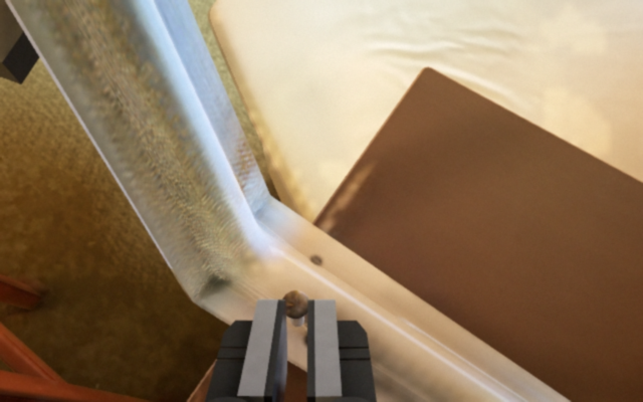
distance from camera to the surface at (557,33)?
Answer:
637 millimetres
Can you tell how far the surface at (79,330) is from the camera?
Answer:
994 millimetres
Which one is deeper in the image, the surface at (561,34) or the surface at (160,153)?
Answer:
the surface at (561,34)
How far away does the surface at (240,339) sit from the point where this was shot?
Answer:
139 millimetres
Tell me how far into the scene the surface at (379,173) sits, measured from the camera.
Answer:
198 millimetres
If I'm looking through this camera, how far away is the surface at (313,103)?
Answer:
627 millimetres
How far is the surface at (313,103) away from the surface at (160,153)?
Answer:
515 millimetres
